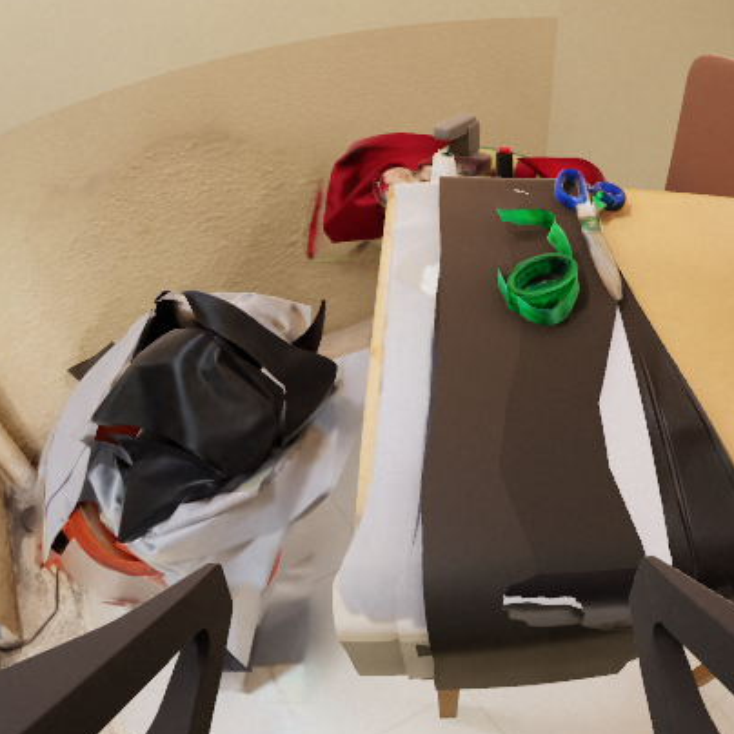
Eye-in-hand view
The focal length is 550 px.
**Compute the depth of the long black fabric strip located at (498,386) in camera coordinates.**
0.375 m, roughly.

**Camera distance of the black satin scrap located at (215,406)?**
Roughly 0.901 m.

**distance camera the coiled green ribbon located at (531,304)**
It's about 0.421 m away.

